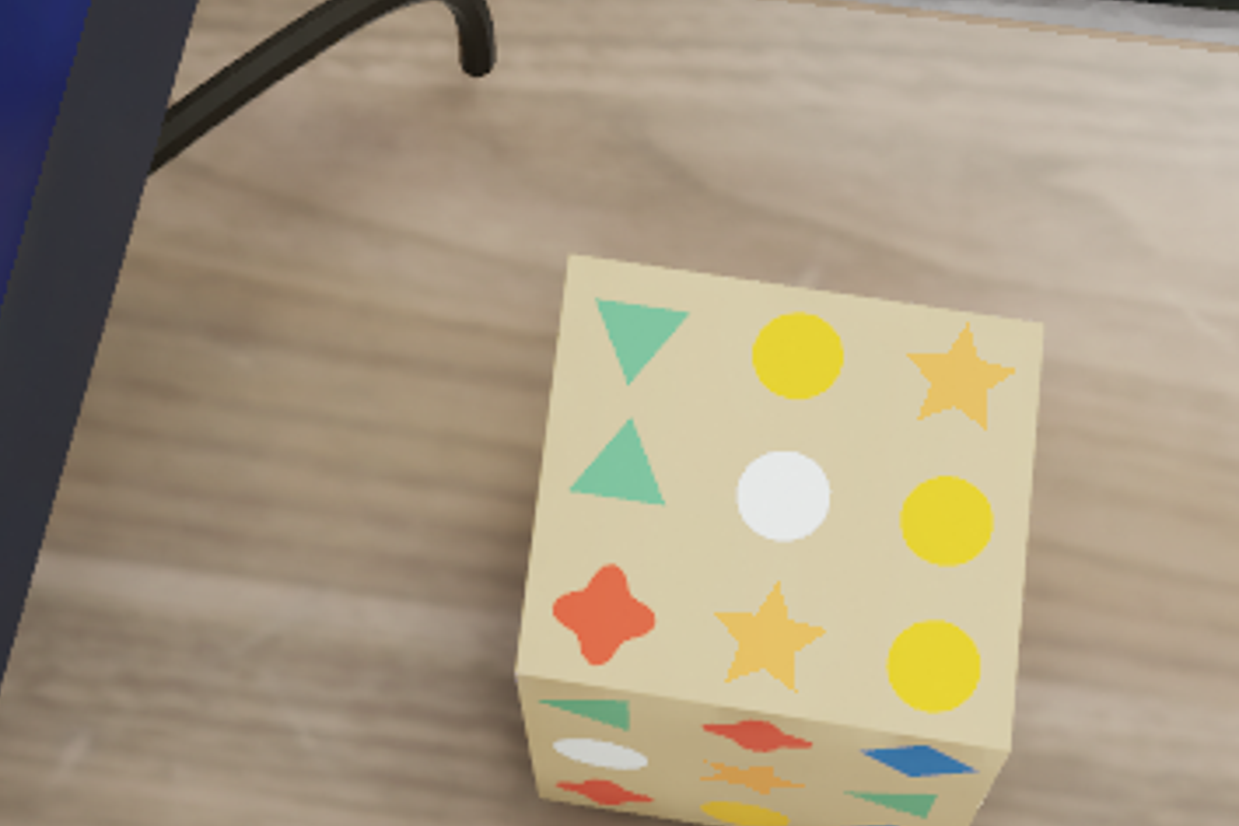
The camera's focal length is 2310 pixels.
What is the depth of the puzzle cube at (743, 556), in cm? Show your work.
Real size: about 5.9 cm
Edge pixels: (532, 528), (1021, 593)
Apparent size = sqrt((1021 - 532)^2 + (593 - 528)^2) = 493 px
Distance = focal length * real size / apparent size = 2310 * 5.9 / 493 = 27.6 cm
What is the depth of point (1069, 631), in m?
0.34
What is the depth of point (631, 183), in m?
0.35
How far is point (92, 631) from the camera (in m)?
0.34
